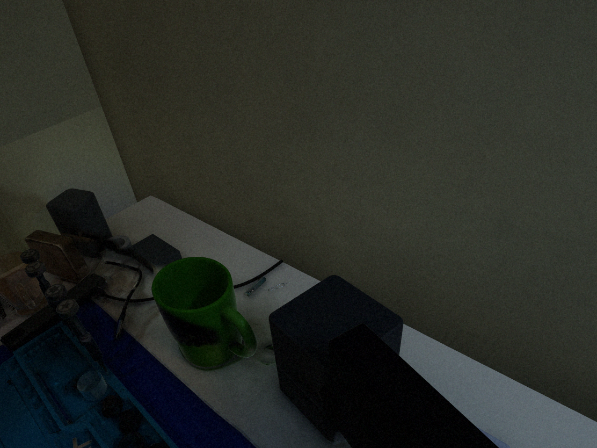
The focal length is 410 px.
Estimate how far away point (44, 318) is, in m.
0.545
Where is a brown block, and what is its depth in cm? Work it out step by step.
Pixel: (64, 248)
Opposite edges: (42, 231), (76, 281)
Apparent size = √((76 - 42)² + (281 - 231)²) = 60 px
Real size ≈ 9.1 cm
Depth = focal length × real size / apparent size = 410 × 9.1 / 60 = 62.2 cm
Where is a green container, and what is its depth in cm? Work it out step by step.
Pixel: (202, 297)
Opposite edges: (181, 258), (222, 363)
Apparent size = √((222 - 181)² + (363 - 258)²) = 113 px
Real size ≈ 12.8 cm
Depth = focal length × real size / apparent size = 410 × 12.8 / 113 = 46.4 cm
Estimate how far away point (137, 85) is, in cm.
63.3
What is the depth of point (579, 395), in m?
0.408
